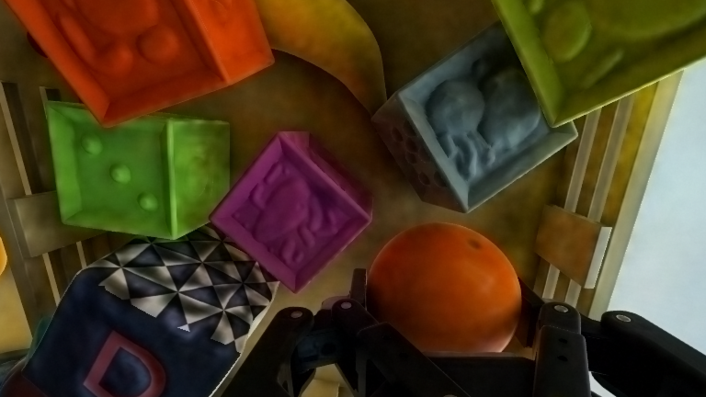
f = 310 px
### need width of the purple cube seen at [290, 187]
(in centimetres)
5.4

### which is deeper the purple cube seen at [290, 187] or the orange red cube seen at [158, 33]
purple cube

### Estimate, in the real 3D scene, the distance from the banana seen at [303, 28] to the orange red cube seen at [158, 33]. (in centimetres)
6.3

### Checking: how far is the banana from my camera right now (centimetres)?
13.6

